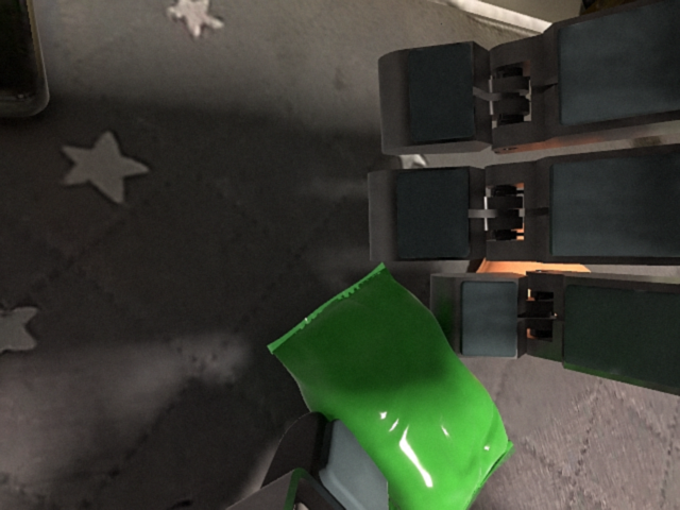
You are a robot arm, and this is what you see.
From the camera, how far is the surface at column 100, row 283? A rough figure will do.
The estimated depth of the surface at column 100, row 283 from the camera is 14 centimetres.
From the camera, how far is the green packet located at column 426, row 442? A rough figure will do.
The estimated depth of the green packet located at column 426, row 442 from the camera is 11 centimetres.
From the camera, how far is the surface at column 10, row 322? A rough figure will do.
The estimated depth of the surface at column 10, row 322 from the camera is 12 centimetres.
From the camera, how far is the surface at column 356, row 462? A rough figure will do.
The estimated depth of the surface at column 356, row 462 from the camera is 10 centimetres.
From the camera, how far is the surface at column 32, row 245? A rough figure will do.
The estimated depth of the surface at column 32, row 245 from the camera is 13 centimetres.
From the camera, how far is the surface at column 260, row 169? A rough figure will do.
The estimated depth of the surface at column 260, row 169 from the camera is 18 centimetres.
